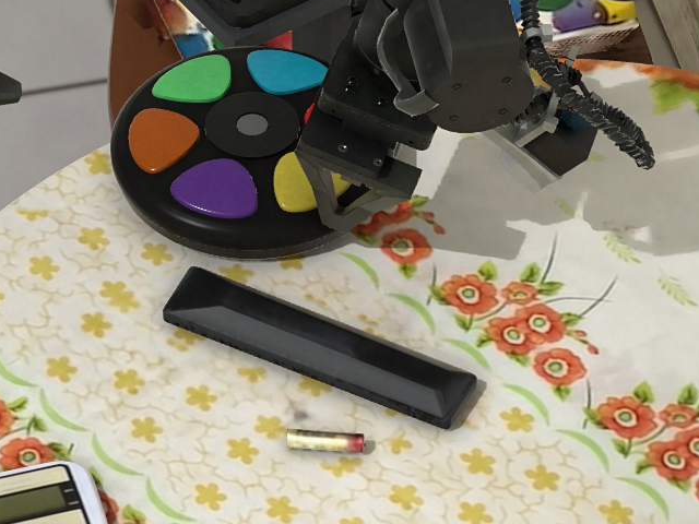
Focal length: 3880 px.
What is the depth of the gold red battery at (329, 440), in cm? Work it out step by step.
Real size ≈ 4.2 cm
Opposite edges: (286, 437), (365, 443)
Size in the image = sqrt((365 - 286)^2 + (443 - 437)^2) = 79 px
Depth = focal length * real size / size in the image = 3880 * 4.2 / 79 = 206.3 cm
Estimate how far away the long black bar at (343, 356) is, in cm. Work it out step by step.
Real size ≈ 17.7 cm
Opposite edges: (174, 291), (465, 404)
Size in the image = sqrt((465 - 174)^2 + (404 - 291)^2) = 312 px
Depth = focal length * real size / size in the image = 3880 * 17.7 / 312 = 220.1 cm
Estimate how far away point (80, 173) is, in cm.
222.6
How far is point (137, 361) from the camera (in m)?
2.12
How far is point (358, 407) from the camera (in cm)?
209.4
